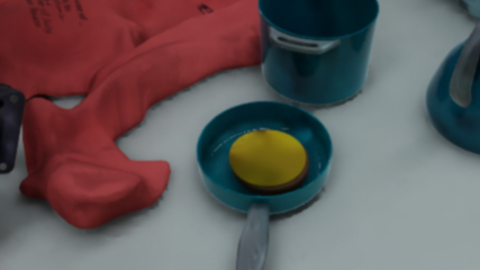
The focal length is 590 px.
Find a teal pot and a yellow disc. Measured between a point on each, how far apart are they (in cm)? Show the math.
Teal pot: pixel (315, 66), depth ≈ 53.7 cm
Yellow disc: pixel (247, 153), depth ≈ 50.5 cm
Gap across the image ≈ 9.7 cm
Depth gap = 53.7 - 50.5 = 3.2 cm
Straight-line distance = sqrt(gap across the image^2 + depth gap^2) = sqrt(9.7^2 + 3.2^2) = 10.2 cm
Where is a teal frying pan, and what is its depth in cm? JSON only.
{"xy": [305, 129], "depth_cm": 54.1}
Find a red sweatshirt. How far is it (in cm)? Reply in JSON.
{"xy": [62, 33], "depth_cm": 57.9}
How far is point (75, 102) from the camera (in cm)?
56.3
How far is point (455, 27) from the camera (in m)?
0.685
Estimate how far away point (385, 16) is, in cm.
69.2
